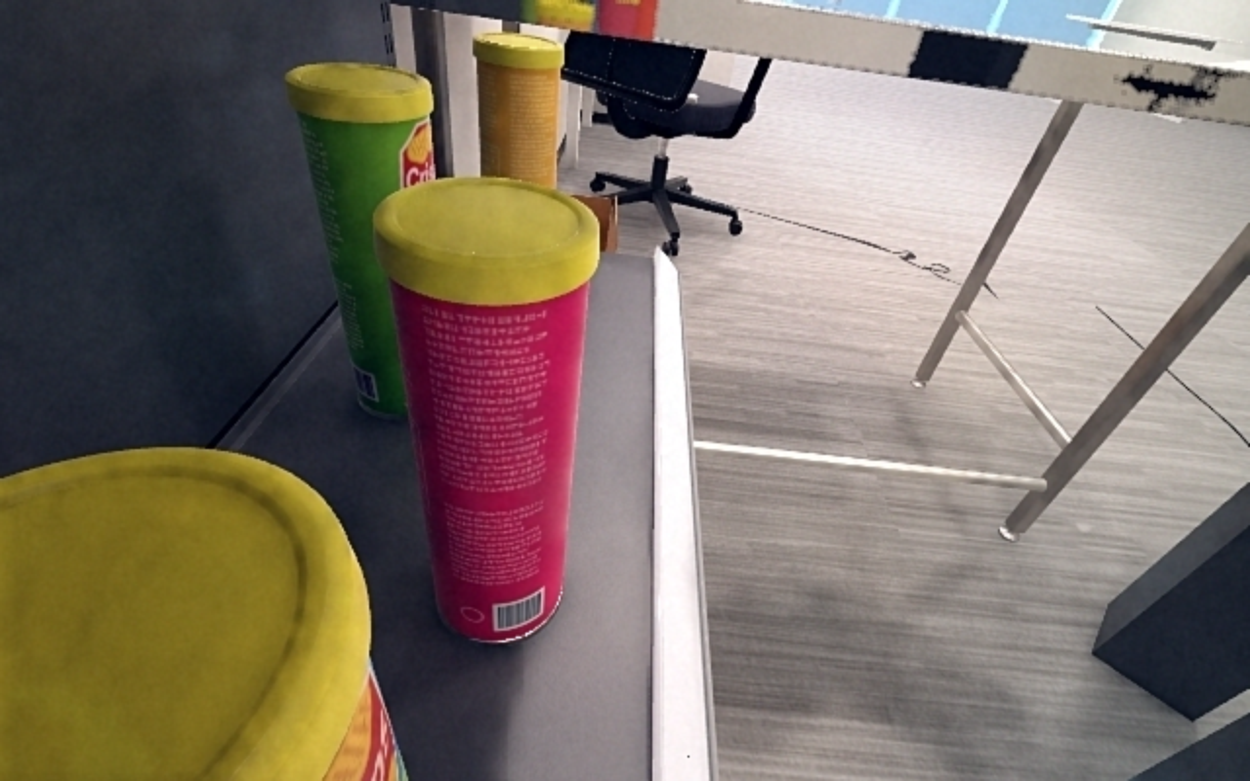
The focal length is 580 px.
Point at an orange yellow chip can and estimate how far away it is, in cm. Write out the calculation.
Pixel: (526, 129)
Edges: (478, 122), (558, 125)
Apparent size = √((558 - 478)² + (125 - 122)²) = 80 px
Actual size ≈ 6.5 cm
Depth = focal length × actual size / apparent size = 580 × 6.5 / 80 = 47.1 cm
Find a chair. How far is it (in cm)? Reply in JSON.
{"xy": [670, 73], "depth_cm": 162.0}
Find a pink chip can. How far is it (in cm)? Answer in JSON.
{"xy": [489, 469], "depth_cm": 21.1}
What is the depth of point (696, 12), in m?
0.575
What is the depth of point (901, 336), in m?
1.712
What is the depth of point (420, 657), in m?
0.283
